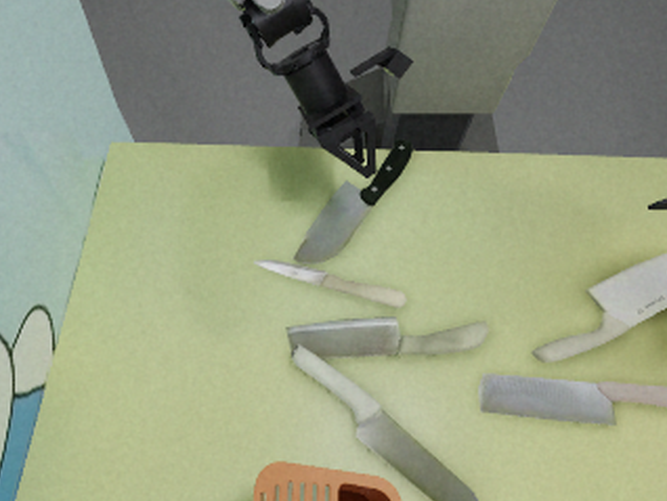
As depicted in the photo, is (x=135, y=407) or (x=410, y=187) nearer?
(x=135, y=407)

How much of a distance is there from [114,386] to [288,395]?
243 mm

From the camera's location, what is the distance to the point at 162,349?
2.524 ft

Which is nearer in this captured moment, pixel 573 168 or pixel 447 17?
pixel 447 17

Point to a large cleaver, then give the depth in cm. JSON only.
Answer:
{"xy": [638, 292], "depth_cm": 84.0}

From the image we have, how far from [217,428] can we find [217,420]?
0.010m

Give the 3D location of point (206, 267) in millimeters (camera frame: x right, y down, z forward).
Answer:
(-204, 22, 822)

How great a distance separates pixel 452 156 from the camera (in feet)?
3.032

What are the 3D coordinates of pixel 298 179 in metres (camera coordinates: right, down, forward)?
(-0.067, -0.123, 0.893)

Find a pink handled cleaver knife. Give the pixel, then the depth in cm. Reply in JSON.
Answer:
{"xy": [563, 403], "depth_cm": 77.4}

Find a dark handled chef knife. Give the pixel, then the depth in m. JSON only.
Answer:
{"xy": [336, 235], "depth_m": 0.849}

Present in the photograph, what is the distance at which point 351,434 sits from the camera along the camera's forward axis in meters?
0.746

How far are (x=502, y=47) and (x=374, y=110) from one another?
0.544 meters

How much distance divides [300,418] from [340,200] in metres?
0.329

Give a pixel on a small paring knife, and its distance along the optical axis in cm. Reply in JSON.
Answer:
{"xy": [397, 300], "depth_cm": 80.8}

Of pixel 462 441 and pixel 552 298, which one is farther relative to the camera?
pixel 552 298

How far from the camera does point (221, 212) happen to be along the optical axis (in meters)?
0.860

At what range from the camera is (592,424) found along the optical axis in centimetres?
77.4

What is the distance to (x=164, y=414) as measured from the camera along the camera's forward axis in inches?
28.99

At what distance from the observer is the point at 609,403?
0.776m

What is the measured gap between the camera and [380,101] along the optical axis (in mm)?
1298
